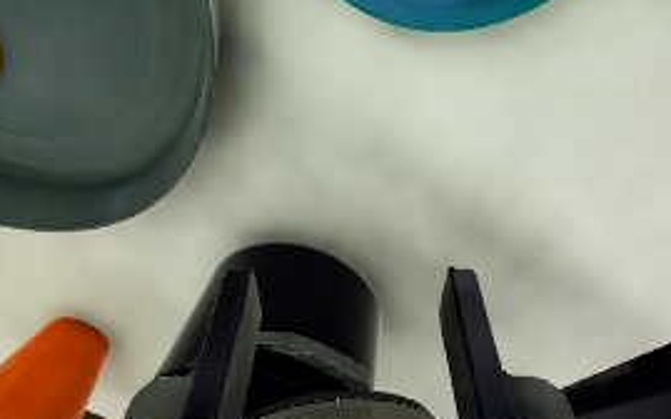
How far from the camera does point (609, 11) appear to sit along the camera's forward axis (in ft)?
0.487

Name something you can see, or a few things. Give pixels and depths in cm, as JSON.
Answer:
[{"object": "orange cup", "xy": [28, 412], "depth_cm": 31.8}]

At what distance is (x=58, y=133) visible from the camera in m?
0.233

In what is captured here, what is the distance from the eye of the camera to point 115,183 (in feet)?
0.781

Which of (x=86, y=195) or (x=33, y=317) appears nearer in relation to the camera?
(x=86, y=195)

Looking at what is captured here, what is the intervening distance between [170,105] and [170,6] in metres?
0.049

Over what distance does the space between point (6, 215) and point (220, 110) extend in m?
0.131

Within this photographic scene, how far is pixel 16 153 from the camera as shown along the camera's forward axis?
24.8 cm

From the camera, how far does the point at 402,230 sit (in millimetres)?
245

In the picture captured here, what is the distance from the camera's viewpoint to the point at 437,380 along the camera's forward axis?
33.8cm

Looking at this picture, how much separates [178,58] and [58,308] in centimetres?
27.1

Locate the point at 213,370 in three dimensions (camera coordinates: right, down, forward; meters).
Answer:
(-0.025, 0.032, 0.100)

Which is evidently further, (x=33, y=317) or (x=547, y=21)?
(x=33, y=317)

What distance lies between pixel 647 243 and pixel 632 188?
3.8cm

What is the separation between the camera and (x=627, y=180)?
0.644 ft

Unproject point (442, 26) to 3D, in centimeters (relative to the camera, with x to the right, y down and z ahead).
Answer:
(3.7, -6.3, 14.1)

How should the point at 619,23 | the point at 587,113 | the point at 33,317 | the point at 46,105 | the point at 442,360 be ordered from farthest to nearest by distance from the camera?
the point at 33,317
the point at 442,360
the point at 46,105
the point at 587,113
the point at 619,23

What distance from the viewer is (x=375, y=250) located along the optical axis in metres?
0.259
